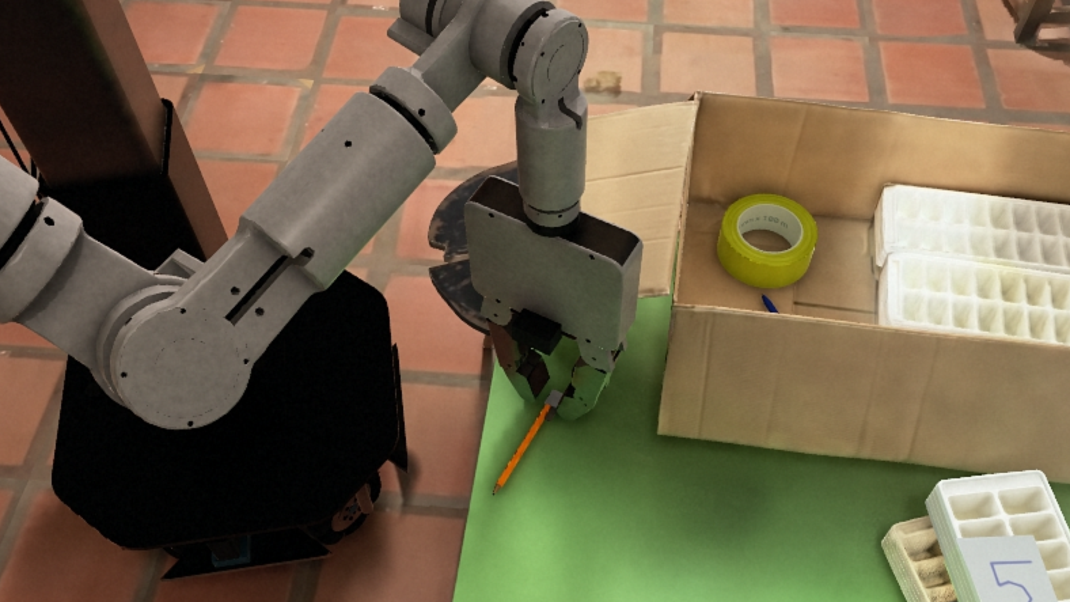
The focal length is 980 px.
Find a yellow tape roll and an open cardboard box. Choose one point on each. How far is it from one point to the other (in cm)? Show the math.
Yellow tape roll: at (782, 275), depth: about 113.4 cm
Open cardboard box: at (733, 358), depth: about 94.8 cm
Gap across the image: about 13.0 cm
Depth gap = 113.4 - 94.8 = 18.6 cm
Straight-line distance = sqrt(gap across the image^2 + depth gap^2) = sqrt(13.0^2 + 18.6^2) = 22.7 cm
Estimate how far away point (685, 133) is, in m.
1.064
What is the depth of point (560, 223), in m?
0.798
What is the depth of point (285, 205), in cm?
63.1
